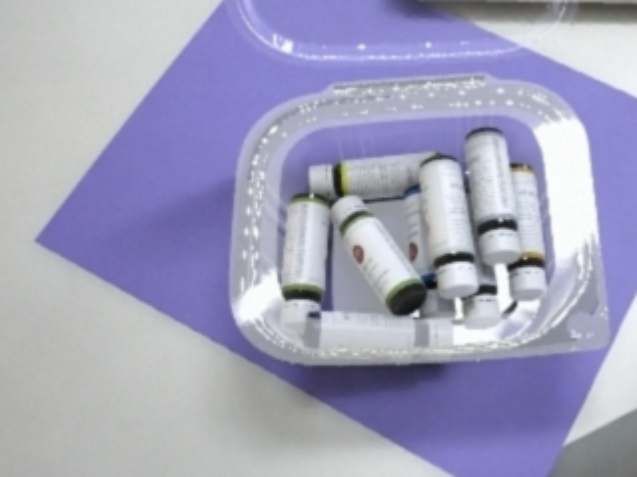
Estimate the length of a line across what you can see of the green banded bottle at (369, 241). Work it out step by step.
True size ≈ 8.0 cm
Opposite edges: (341, 199), (415, 311)
Size in pixels = √((415 − 341)² + (311 − 199)²) = 134 px
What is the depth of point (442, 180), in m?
0.52
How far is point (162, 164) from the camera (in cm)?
58.0
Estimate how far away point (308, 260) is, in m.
0.52
